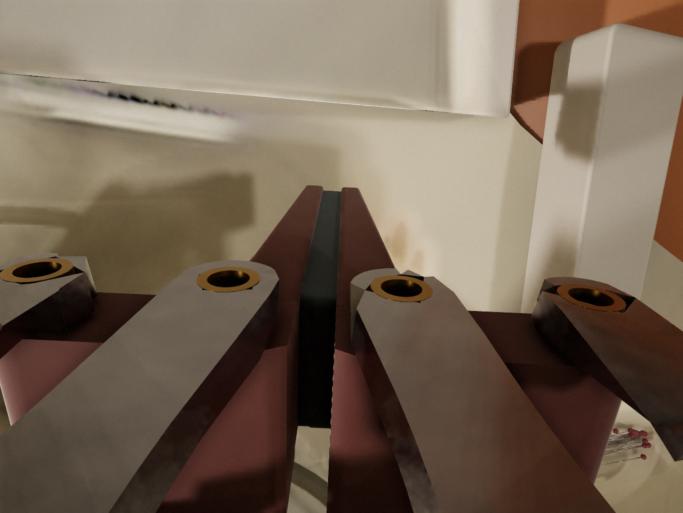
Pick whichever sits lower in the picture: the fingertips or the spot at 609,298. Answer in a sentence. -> In the picture, the spot at 609,298 appears lower than the fingertips.
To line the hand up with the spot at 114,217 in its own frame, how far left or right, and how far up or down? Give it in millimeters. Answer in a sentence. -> The gripper should go 92 millimeters to the left and 18 millimeters down.
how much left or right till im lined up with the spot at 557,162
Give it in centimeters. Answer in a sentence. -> Compared with the fingertips, the spot at 557,162 sits off to the side by 8.6 centimeters to the right.
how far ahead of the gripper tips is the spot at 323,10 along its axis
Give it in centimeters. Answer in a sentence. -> The approach-axis offset between the TCP and the spot at 323,10 is 2.9 centimeters.
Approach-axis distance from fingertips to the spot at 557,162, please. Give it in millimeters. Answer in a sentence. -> In the gripper's forward direction, the gap from the tips to the spot at 557,162 measures 71 millimeters.
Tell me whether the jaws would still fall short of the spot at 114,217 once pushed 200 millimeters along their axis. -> No.
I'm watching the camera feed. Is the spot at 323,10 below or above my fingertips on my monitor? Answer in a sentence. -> The spot at 323,10 appears above the fingertips in the shot.
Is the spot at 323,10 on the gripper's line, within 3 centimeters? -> No.
